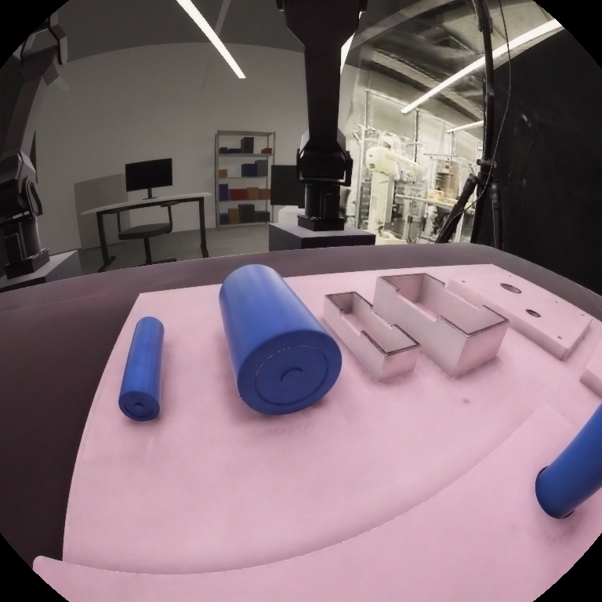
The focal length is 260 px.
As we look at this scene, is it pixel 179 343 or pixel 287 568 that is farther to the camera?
pixel 179 343

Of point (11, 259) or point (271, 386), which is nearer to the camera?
point (271, 386)

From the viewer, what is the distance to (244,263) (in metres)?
0.245

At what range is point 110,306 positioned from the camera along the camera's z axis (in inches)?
6.02

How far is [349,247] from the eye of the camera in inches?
12.70

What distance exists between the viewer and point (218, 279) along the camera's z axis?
202 mm

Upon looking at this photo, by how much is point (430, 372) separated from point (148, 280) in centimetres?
21.8

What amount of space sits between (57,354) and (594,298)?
591mm

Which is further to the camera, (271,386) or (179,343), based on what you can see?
(179,343)

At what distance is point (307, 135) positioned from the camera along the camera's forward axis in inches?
12.95

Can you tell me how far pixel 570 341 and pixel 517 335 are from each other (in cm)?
3.9

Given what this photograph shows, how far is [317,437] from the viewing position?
7.1cm

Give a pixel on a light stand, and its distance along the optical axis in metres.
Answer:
[484, 176], 0.436 metres

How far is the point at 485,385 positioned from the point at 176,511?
119 millimetres

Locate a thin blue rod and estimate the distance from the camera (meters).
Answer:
(143, 371), 0.073 meters

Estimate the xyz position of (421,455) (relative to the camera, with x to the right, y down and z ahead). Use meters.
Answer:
(0.036, 0.046, 0.063)

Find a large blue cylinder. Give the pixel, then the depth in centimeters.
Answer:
(281, 348), 6.7 centimeters

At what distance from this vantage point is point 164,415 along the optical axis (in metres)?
0.074

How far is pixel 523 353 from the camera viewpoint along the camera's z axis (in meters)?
0.106

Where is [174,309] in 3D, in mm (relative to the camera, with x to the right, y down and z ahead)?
(-74, 5, 141)
